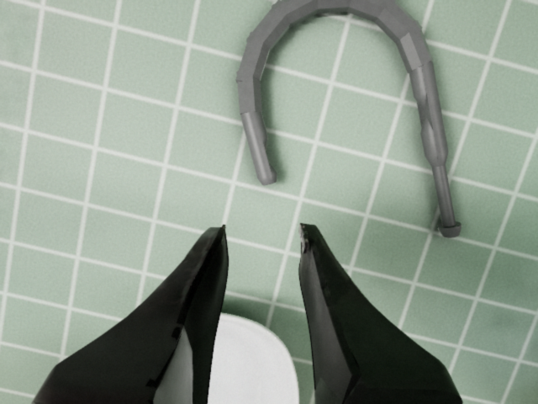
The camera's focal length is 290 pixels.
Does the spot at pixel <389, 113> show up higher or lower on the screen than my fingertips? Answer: higher
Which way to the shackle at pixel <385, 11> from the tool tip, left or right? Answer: right
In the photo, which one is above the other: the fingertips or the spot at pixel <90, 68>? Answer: the spot at pixel <90, 68>
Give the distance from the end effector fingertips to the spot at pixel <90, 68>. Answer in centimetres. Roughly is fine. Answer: about 17 cm
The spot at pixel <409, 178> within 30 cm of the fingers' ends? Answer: yes
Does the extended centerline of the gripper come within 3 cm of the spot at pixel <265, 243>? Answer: no
